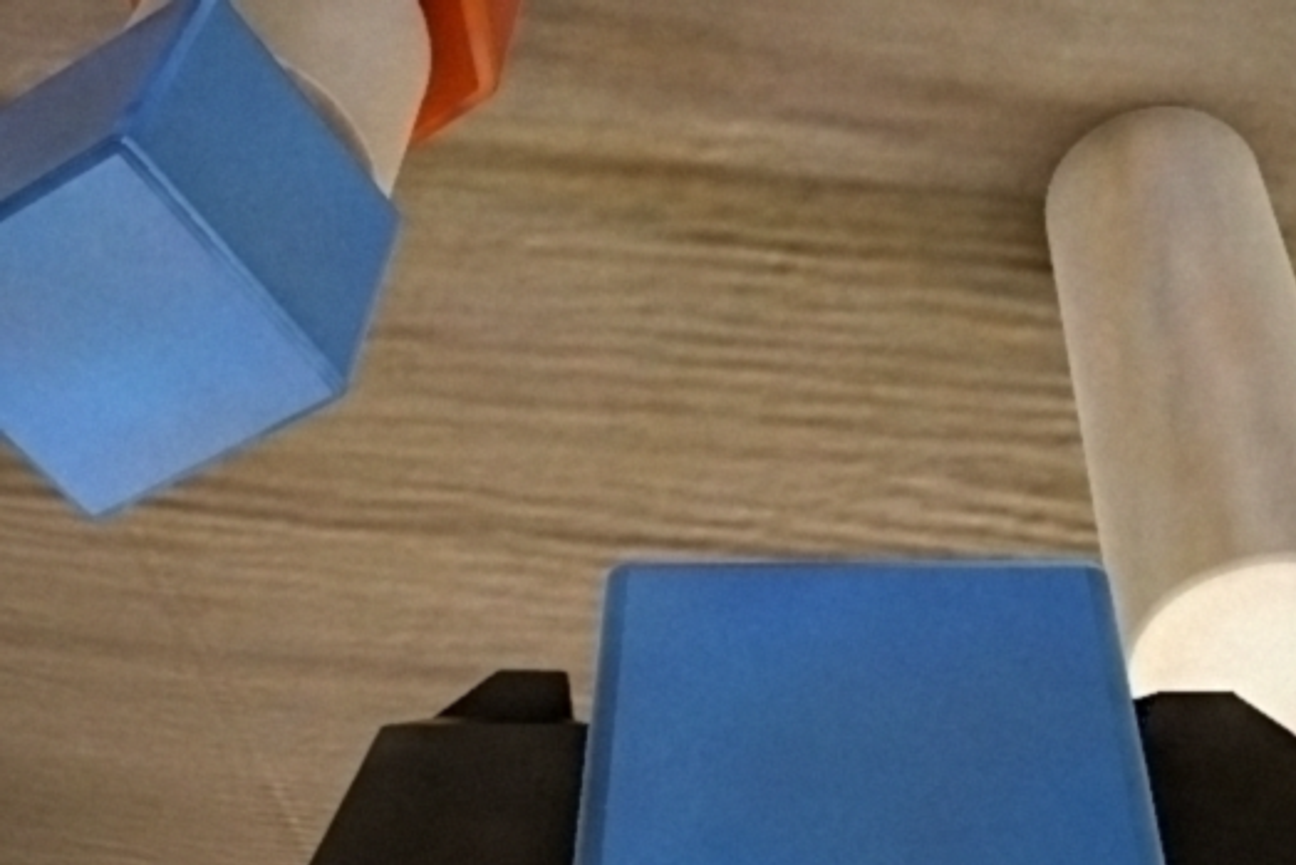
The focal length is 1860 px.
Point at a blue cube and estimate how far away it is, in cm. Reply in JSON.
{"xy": [263, 254], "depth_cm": 15.2}
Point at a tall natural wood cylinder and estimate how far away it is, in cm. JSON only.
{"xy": [1205, 558], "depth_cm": 18.4}
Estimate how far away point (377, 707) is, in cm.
32.4
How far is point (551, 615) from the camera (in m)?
0.309
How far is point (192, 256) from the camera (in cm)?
14.7
